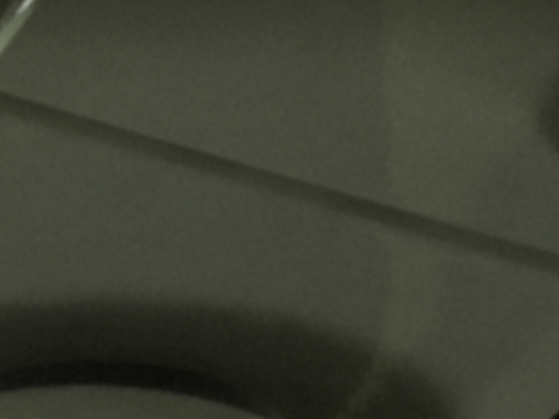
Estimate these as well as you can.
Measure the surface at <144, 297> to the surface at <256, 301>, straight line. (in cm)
About 1.4 cm, straight-line.

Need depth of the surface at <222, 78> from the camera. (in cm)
19.4 cm, roughly.

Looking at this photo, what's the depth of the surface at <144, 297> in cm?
23.2 cm.

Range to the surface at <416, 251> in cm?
Looks like 22.4 cm.

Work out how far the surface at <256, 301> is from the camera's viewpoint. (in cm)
Depth: 23.4 cm.

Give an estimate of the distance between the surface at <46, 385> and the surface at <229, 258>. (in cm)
Roughly 3.6 cm.

